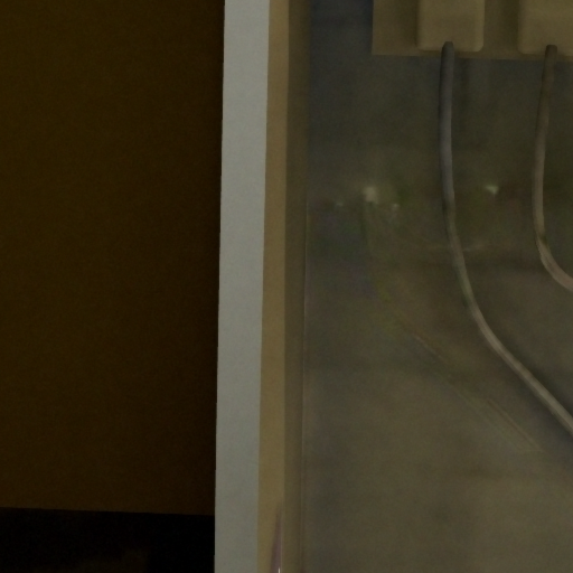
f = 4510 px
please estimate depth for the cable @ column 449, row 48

2.61m

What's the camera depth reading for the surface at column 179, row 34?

2.04m

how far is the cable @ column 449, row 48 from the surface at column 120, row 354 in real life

0.57m

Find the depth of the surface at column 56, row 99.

2.05m

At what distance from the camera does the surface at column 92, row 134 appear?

2.06m

